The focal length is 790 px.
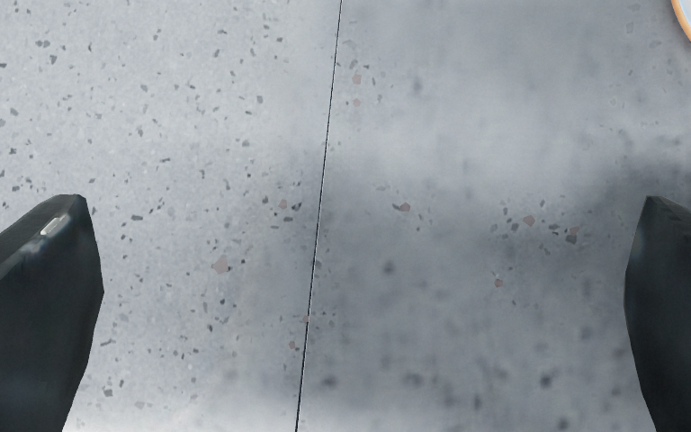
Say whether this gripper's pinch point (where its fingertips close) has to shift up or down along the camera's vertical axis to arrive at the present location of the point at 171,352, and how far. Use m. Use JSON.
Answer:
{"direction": "down", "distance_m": 0.028}

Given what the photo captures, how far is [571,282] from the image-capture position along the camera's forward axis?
0.591 ft

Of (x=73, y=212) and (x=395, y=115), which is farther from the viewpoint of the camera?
(x=395, y=115)

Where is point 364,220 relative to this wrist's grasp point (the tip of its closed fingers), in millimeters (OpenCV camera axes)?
(2, -3, 59)

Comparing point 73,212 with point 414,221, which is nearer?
point 73,212

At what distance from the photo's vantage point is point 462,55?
0.606 ft

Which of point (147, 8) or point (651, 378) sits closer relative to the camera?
point (651, 378)

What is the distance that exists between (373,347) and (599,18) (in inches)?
3.65

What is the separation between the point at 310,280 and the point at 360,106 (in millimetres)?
42

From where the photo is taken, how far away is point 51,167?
0.614ft

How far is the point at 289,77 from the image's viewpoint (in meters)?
0.19

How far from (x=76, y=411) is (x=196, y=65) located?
8.5 centimetres

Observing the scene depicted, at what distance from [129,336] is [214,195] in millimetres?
38

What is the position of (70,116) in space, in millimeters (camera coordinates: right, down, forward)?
(-65, -24, 188)

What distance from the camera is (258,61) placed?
0.613 feet

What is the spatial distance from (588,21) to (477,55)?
2.7cm

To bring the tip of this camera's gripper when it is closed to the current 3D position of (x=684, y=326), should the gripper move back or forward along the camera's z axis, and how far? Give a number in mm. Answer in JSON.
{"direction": "back", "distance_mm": 24}

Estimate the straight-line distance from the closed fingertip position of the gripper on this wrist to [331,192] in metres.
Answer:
0.06

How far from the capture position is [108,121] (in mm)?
187

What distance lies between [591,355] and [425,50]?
0.08 meters

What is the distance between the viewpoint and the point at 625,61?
18.3 cm

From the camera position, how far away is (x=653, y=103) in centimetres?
18.2

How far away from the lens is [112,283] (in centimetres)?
18.5

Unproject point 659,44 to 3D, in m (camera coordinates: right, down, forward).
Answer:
(0.073, -0.040, 0.183)

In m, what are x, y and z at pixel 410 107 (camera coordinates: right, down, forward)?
(0.015, -0.025, 0.185)
